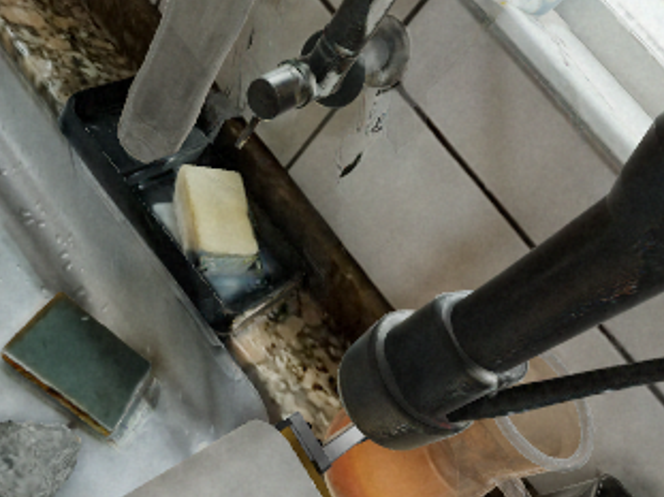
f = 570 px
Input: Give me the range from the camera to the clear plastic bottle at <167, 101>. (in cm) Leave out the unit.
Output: 43.7
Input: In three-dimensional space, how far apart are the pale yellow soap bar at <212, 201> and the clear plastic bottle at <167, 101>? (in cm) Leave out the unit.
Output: 8.6
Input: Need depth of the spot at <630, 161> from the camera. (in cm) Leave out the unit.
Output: 14.7
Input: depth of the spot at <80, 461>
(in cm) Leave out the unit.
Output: 44.6
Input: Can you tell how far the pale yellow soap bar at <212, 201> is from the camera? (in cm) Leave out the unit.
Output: 46.9
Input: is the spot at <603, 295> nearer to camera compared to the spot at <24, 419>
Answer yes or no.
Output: Yes
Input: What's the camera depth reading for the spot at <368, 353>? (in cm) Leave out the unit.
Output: 20.9
